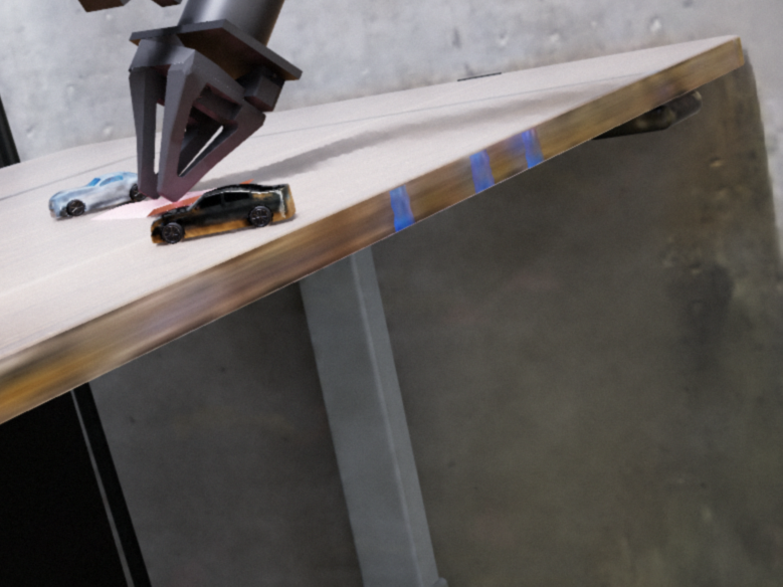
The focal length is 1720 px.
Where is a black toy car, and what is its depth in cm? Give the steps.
Pixel: (244, 210)
Edges: (151, 223), (292, 197)
Size in the image = sqrt((292 - 151)^2 + (223 - 197)^2) = 143 px
Actual size: about 7.3 cm
Distance from the camera = focal length * actual size / size in the image = 1720 * 7.3 / 143 = 87.8 cm
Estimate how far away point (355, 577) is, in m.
1.775
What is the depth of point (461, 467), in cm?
167.6
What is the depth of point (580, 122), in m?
1.129
